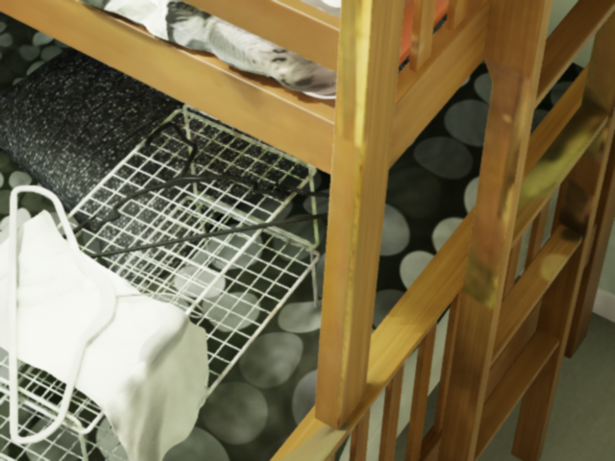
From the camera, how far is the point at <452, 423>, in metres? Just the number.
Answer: 2.96
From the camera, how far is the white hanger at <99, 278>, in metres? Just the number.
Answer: 2.39
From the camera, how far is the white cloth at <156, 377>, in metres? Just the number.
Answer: 2.33
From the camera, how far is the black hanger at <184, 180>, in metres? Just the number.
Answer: 2.53
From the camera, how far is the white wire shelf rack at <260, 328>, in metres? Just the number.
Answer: 2.59
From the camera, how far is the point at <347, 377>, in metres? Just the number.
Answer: 2.44
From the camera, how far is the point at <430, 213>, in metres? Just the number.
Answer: 2.95
